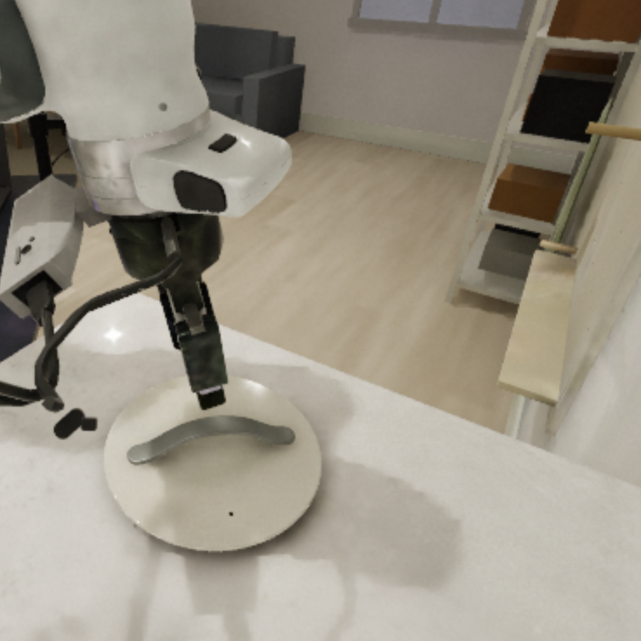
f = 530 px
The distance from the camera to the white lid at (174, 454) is 473 mm.
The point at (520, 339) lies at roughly 1341 mm from the camera.
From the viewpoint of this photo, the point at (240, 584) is 407 mm away.
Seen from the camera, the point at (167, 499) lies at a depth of 435 mm.
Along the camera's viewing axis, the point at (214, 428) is 468 mm out.
